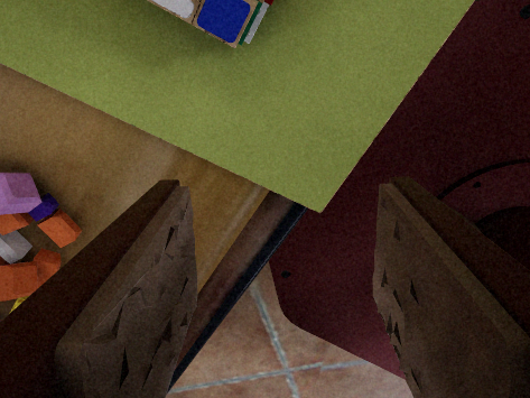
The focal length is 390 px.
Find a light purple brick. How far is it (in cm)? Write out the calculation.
Position in the image: (0, 190)
Edges: (4, 172), (19, 212)
Apparent size = √((19 - 4)² + (212 - 172)²) = 43 px
Actual size ≈ 1.9 cm
Depth = focal length × actual size / apparent size = 390 × 1.9 / 43 = 17.2 cm
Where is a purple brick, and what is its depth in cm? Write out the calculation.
Position in the image: (46, 209)
Edges: (32, 218), (53, 197)
Apparent size = √((53 - 32)² + (218 - 197)²) = 30 px
Actual size ≈ 1.4 cm
Depth = focal length × actual size / apparent size = 390 × 1.4 / 30 = 18.2 cm
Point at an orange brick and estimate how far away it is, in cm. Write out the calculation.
Position in the image: (53, 223)
Edges: (50, 238), (70, 218)
Apparent size = √((70 - 50)² + (238 - 218)²) = 28 px
Actual size ≈ 1.4 cm
Depth = focal length × actual size / apparent size = 390 × 1.4 / 28 = 19.5 cm
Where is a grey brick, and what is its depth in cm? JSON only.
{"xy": [8, 244], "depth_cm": 19.2}
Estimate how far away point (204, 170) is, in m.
0.184
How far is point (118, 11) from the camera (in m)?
0.149
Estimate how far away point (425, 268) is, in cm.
4.5
